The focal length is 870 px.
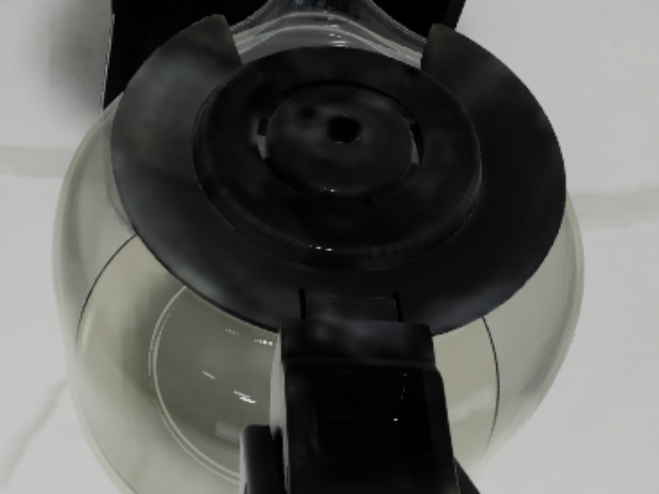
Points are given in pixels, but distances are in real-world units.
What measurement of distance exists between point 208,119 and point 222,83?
0.011m

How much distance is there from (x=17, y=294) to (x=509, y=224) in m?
0.209

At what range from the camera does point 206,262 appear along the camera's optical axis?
163 mm

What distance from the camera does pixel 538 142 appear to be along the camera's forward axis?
19.5cm

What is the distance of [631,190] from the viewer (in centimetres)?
40.3

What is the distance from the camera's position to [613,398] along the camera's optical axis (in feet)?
1.107

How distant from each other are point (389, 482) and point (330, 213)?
0.059 meters

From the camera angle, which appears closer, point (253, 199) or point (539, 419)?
point (253, 199)

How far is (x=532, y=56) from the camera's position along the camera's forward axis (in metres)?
0.448

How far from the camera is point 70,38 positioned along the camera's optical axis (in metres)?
0.407

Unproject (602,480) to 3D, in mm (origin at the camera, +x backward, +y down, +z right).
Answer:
(-316, 83, 95)

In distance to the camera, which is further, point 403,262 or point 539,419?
point 539,419

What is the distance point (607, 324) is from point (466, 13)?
0.603ft

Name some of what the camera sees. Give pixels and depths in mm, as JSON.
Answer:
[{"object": "glass coffee pot", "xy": [305, 285], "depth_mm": 164}]

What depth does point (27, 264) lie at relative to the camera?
0.328 meters

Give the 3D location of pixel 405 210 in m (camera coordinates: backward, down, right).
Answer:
(-0.175, -0.007, 0.014)

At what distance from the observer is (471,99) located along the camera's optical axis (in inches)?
7.94
